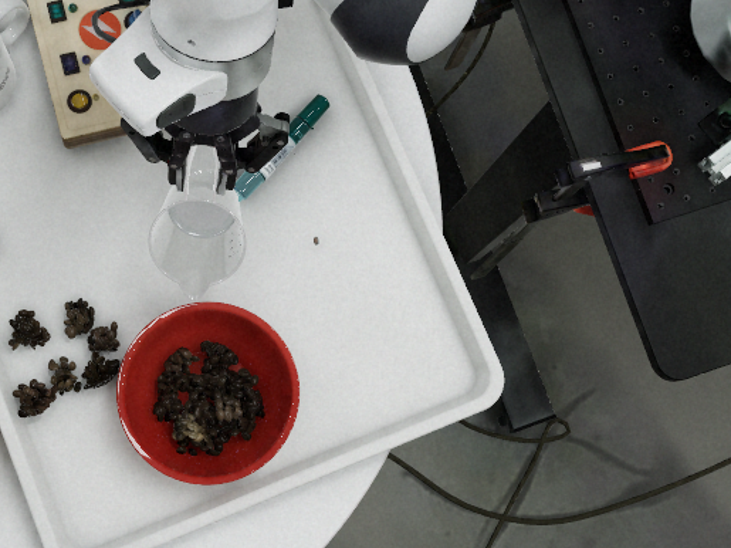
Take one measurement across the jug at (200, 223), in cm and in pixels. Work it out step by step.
Physical span ≈ 8.1 cm
Edges: (163, 203), (246, 247)
Span in the image = √((246 - 163)² + (247 - 203)²) = 94 px
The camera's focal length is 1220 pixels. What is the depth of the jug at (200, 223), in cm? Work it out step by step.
Distance from the camera = focal length × physical span / span in the image = 1220 × 8.1 / 94 = 105.1 cm
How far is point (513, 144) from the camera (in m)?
1.491
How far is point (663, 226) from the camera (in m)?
1.095
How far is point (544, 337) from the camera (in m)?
1.935
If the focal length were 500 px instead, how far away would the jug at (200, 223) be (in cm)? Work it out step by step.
Distance from the camera = focal length × physical span / span in the image = 500 × 8.1 / 94 = 43.1 cm
